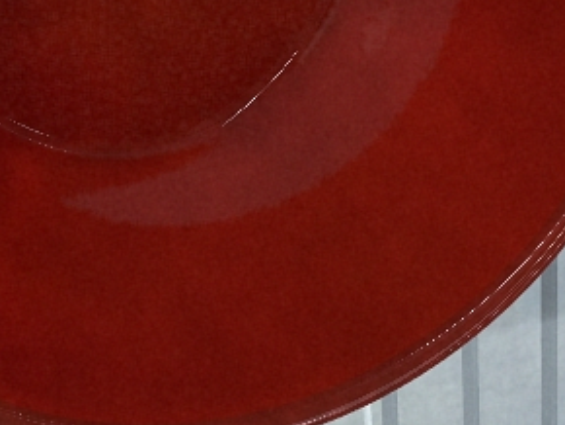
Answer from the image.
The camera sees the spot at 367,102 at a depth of 273 mm.
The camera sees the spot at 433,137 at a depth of 267 mm.
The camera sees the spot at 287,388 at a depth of 244 mm.
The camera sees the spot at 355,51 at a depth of 274 mm.
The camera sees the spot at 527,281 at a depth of 250 mm.
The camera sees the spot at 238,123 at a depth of 274 mm.
